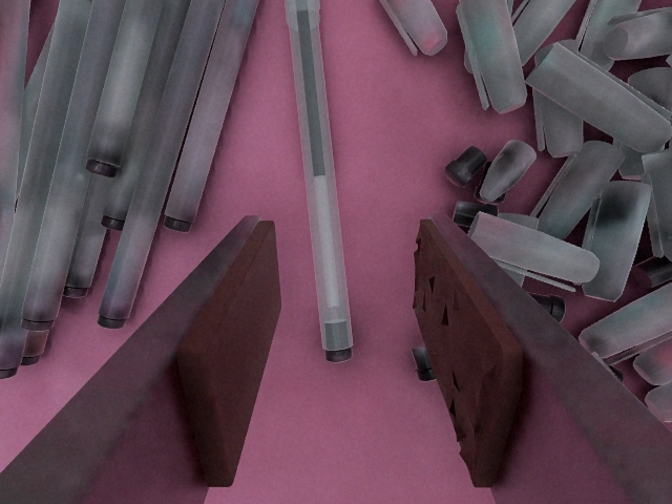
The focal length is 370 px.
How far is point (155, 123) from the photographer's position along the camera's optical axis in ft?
0.392

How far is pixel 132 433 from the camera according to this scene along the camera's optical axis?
0.029 meters

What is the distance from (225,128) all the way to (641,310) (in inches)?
5.37

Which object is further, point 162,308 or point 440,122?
point 440,122

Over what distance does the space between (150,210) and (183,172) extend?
17 millimetres

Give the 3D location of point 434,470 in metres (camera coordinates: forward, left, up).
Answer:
(0.115, -0.031, -0.069)

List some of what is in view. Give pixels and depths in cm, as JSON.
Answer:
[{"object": "loose pen cap", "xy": [539, 246], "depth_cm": 9.1}, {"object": "clear pen", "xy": [307, 37], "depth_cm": 11.2}]

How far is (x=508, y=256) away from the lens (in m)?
0.094

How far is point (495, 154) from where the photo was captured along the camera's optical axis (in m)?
0.113

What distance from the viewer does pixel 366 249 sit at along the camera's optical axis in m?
0.119

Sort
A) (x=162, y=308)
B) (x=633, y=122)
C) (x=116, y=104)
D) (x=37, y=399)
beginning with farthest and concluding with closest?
(x=37, y=399), (x=116, y=104), (x=633, y=122), (x=162, y=308)

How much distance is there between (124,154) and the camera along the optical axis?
0.121 meters

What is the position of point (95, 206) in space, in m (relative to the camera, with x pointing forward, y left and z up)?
(0.124, 0.082, 0.015)

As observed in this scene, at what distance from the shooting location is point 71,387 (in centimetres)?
13.5

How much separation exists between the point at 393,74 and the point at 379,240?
54mm

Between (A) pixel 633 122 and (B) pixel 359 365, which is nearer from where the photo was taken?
(A) pixel 633 122

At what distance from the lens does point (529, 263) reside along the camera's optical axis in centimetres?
9.3

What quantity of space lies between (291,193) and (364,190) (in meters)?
0.025
